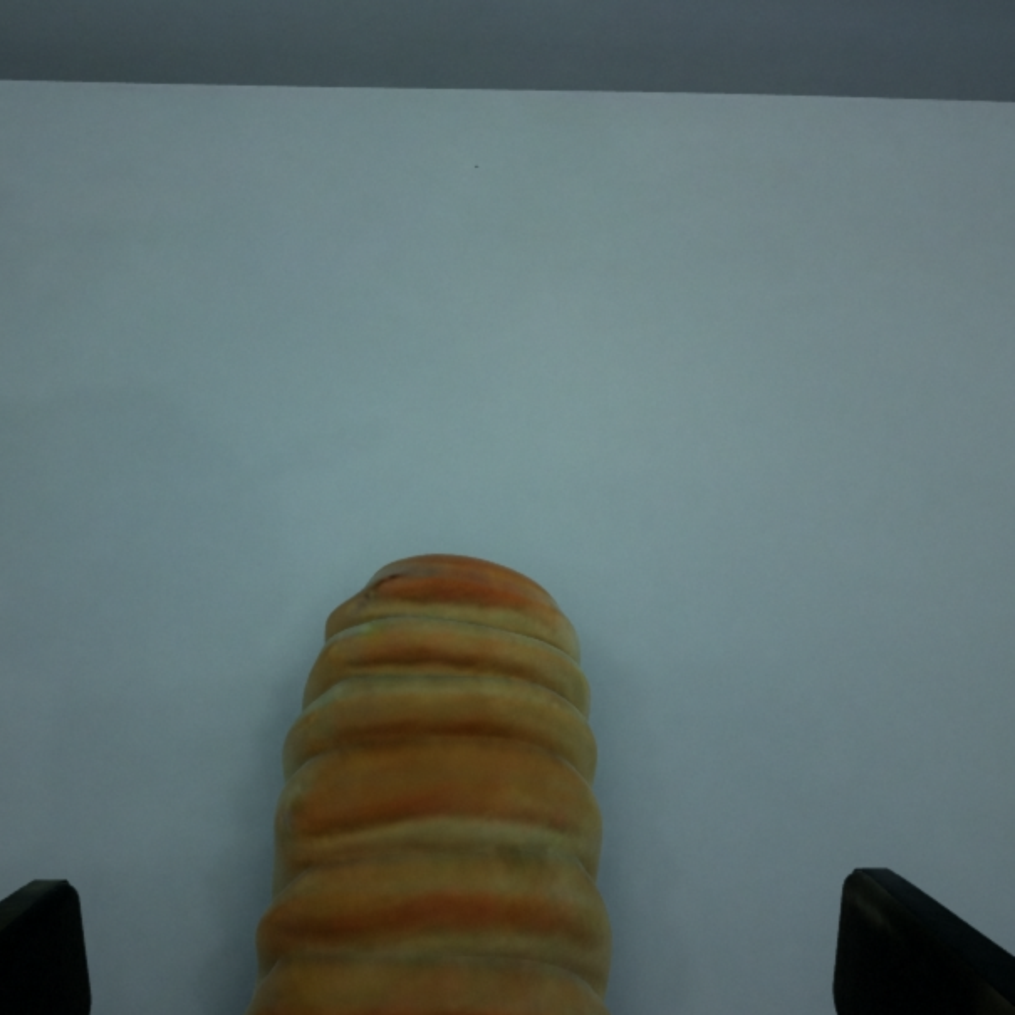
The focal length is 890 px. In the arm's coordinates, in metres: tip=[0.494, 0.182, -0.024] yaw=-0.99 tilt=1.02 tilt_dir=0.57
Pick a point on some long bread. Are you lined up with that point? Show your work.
Long bread: pixel (416, 693)
Spot straight below the gripper: (460, 998)
Gap right in the image ~ -0.010 m
Gap up in the image ~ 0.054 m
Image right, in the arm's axes = (cos(yaw), sin(yaw)) = (cos(-0.99), sin(-0.99)) = (0.549, -0.836)
Image up, in the arm's axes = (-sin(yaw), cos(yaw)) = (0.836, 0.549)
Move = gap right * image right + gap up * image up = -0.010 * (0.549, -0.836) + 0.054 * (0.836, 0.549) = (0.040, 0.038) m
New position = tip + move = (0.494, 0.182) + (0.040, 0.038) = (0.534, 0.220) m
Length of the move = sqrt(0.040**2 + 0.038**2) = 0.055 m
Lined up (within 0.02 m)? 0.055 >= 0.02, so no
